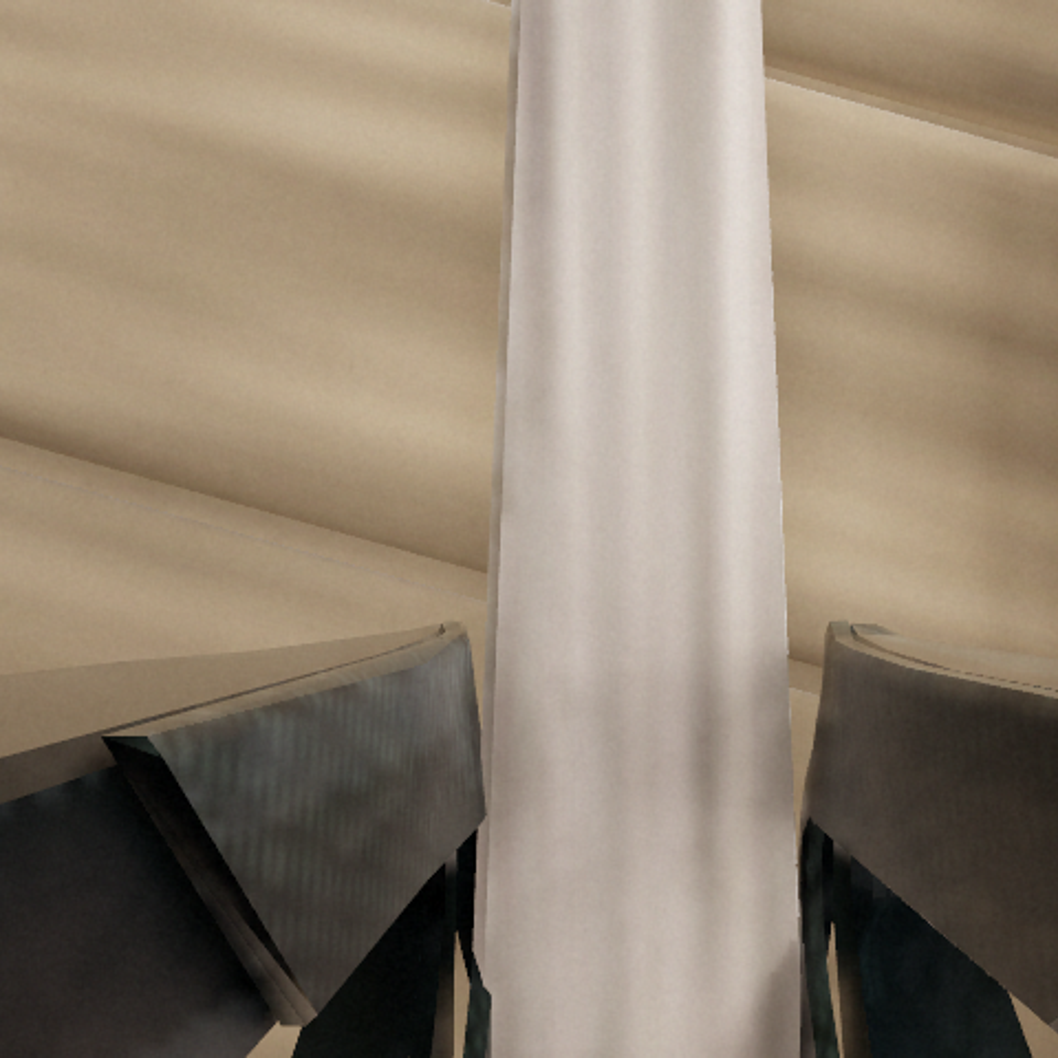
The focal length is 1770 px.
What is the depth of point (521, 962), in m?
0.08
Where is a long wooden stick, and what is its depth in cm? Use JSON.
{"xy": [664, 274], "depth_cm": 8.3}
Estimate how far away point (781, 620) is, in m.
0.08
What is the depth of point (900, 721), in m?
0.06
